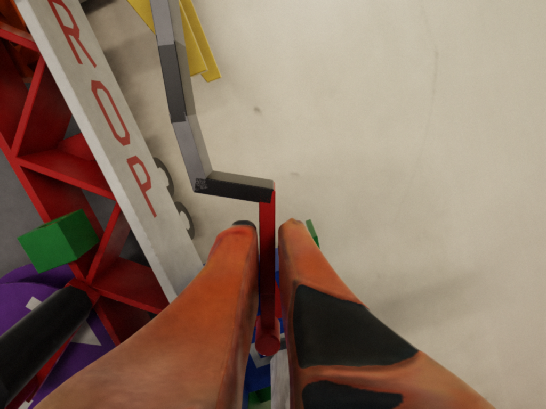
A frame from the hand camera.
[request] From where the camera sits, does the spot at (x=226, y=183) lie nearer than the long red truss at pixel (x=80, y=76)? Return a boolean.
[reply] True
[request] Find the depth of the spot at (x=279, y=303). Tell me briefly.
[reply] The camera sees the spot at (x=279, y=303) at a depth of 5.7 in.
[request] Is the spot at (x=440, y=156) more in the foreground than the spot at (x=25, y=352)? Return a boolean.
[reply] False
